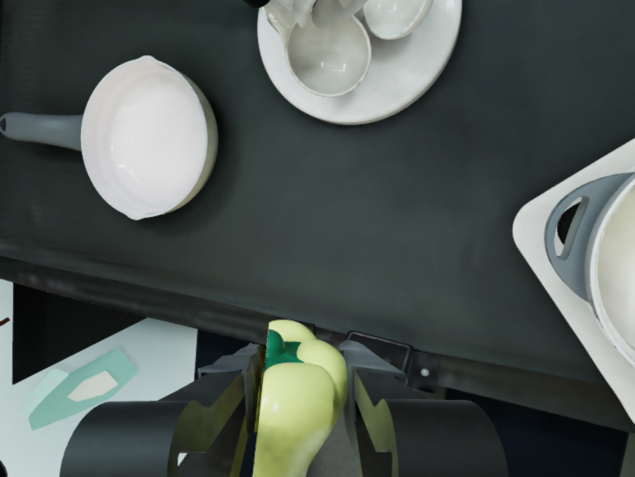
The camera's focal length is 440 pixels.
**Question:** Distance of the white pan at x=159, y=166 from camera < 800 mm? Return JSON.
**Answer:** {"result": true}

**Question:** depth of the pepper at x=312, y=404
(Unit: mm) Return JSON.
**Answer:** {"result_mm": 117}

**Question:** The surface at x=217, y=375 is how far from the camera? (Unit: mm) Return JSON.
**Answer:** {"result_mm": 122}

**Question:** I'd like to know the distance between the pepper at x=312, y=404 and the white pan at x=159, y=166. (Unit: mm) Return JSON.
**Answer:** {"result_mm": 300}

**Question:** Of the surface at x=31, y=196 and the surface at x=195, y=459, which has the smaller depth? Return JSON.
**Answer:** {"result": "surface at x=195, y=459"}

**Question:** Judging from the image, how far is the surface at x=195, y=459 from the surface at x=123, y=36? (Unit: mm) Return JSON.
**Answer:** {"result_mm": 361}

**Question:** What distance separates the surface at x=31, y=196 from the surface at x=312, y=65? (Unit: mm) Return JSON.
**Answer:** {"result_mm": 308}

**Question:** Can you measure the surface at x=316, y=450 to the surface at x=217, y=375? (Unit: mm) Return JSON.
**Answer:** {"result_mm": 37}

